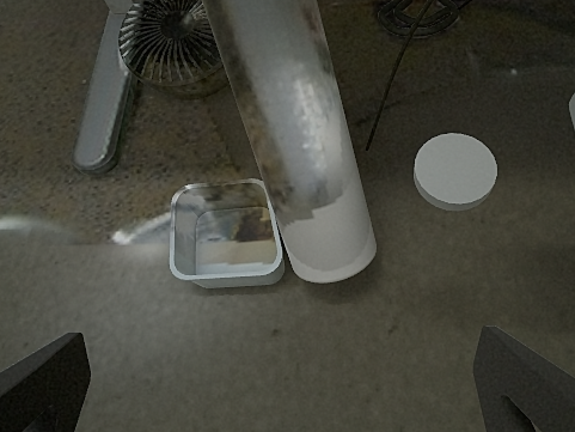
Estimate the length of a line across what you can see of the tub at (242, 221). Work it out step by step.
Physical size ~ 14.0 cm
Edges: (219, 181), (229, 287)
Size in the image = sqrt((229 - 219)**2 + (287 - 181)**2) = 106 px
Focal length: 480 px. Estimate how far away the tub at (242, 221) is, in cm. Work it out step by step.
Distance = focal length * physical size / size in the image = 480 * 14.0 / 106 = 63.4 cm
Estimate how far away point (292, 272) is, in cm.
64.9
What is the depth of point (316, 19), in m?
0.46
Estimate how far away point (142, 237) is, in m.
0.69
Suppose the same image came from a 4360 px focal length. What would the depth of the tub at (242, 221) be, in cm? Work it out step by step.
Distance = focal length * physical size / size in the image = 4360 * 14.0 / 106 = 575.8 cm
